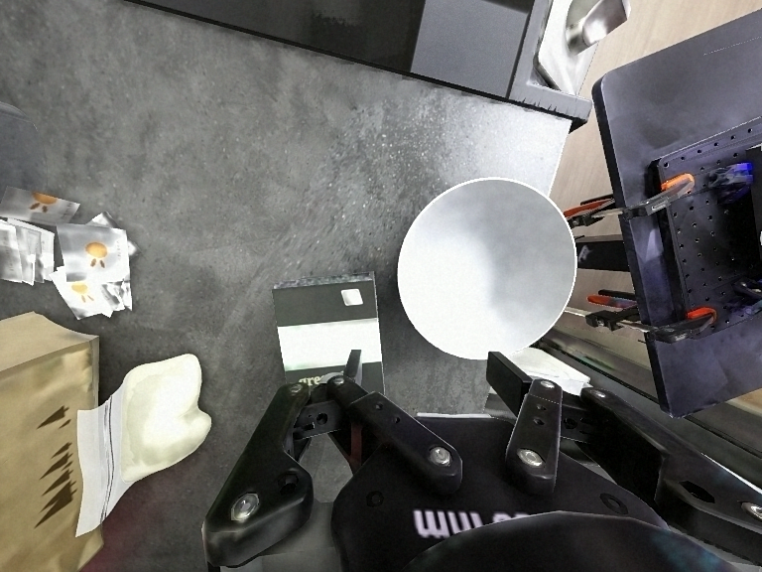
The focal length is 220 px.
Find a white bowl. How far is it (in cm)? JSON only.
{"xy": [493, 261], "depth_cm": 27.3}
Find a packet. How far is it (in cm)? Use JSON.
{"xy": [49, 247], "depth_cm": 25.1}
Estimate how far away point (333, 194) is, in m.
0.257
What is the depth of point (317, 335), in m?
0.191
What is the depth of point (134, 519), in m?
0.312
